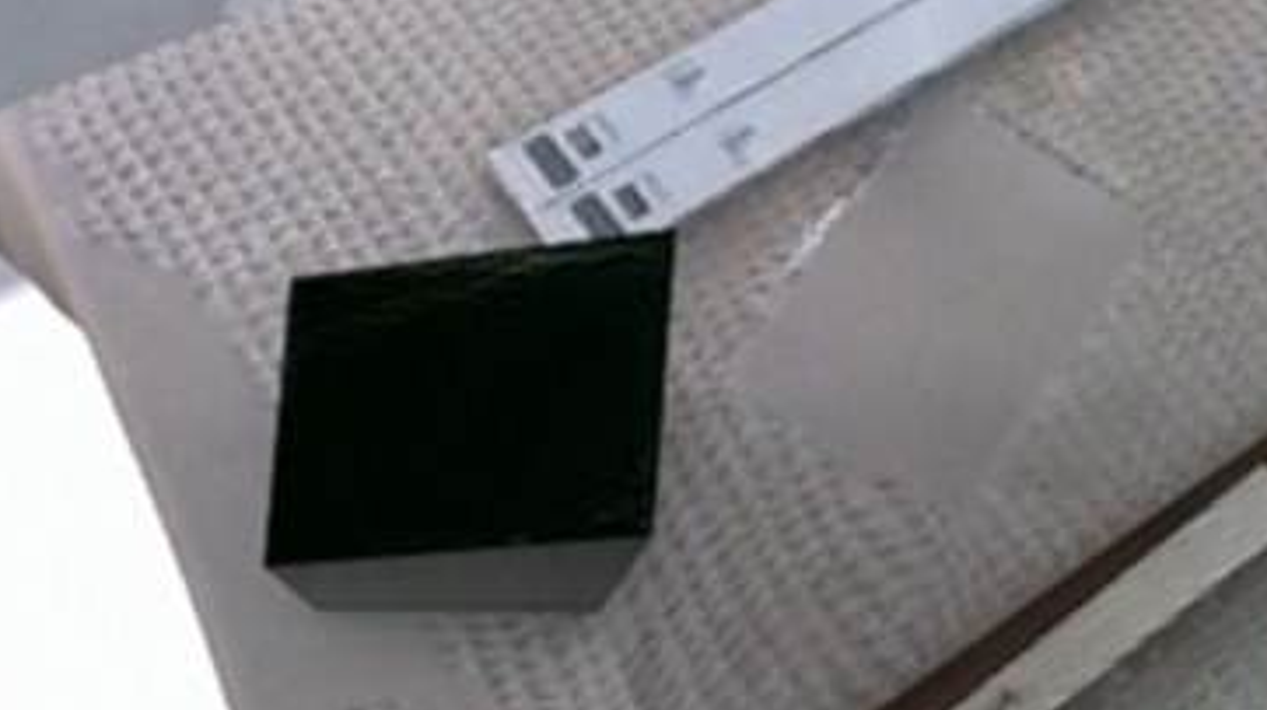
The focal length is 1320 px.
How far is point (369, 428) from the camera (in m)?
0.371
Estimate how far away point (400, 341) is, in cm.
37.9
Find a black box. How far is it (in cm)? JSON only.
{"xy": [418, 428], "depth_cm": 36.9}
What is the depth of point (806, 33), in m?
0.519
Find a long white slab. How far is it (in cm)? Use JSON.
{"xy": [715, 106], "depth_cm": 50.6}
